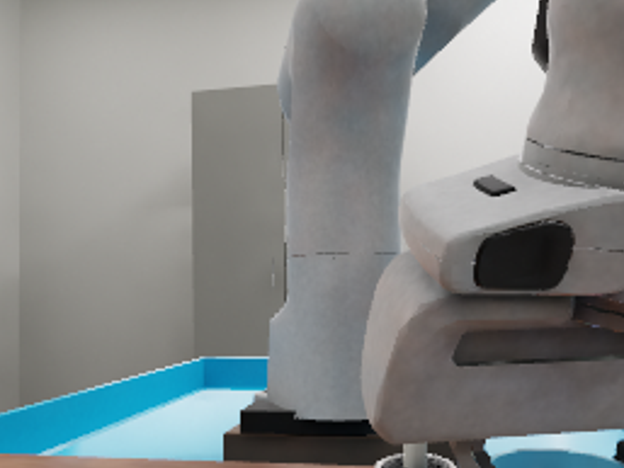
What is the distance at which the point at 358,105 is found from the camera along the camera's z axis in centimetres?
42.6

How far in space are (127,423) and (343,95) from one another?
1.610 ft

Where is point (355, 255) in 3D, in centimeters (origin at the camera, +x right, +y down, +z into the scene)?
(4.0, 2.1, 43.5)

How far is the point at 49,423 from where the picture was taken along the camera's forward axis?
1.749 feet

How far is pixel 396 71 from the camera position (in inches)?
16.48

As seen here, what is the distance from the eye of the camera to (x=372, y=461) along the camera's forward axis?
1.330 ft

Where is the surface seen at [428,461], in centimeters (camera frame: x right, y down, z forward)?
(6.8, 13.2, 27.6)

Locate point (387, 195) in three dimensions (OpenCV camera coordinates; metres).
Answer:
(0.070, -0.033, 0.453)

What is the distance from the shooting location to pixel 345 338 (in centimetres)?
42.2

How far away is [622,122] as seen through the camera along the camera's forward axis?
14.9 cm

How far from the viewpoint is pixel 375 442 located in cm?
40.7

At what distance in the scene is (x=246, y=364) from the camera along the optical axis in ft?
2.785

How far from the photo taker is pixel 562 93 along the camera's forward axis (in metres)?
0.169

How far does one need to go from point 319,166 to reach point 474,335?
0.284 m
